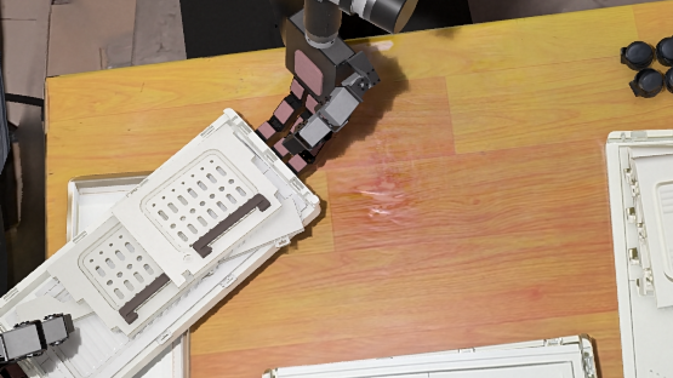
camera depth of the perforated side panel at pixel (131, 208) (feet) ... 6.3
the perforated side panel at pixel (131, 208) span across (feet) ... 0.7
